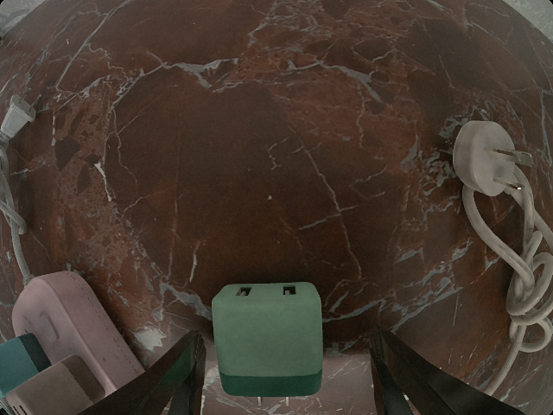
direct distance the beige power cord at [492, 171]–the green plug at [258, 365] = 13.0 centimeters
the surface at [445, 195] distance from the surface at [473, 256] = 4.1 centimeters
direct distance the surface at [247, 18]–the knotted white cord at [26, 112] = 18.4 centimeters
